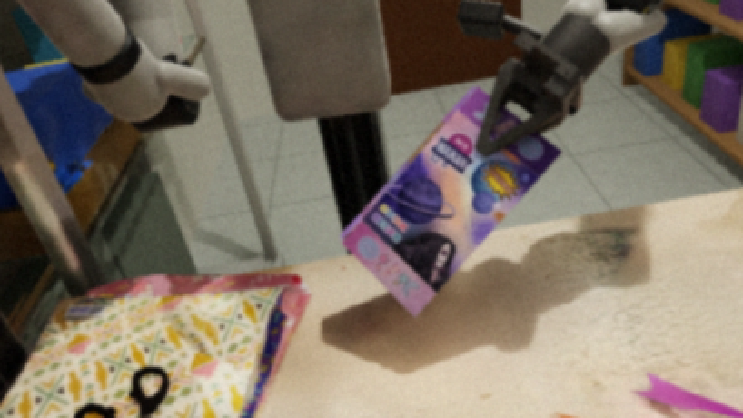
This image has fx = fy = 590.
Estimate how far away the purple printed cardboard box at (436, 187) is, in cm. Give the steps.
Real size ≈ 10.3 cm
Endpoints: (407, 161), (488, 234)
Apparent size = √((488 - 407)² + (234 - 161)²) = 109 px
Distance from the camera = focal length × real size / apparent size = 590 × 10.3 / 109 = 55.8 cm
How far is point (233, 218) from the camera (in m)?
2.308
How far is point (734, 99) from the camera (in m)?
2.034
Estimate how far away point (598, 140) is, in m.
2.376
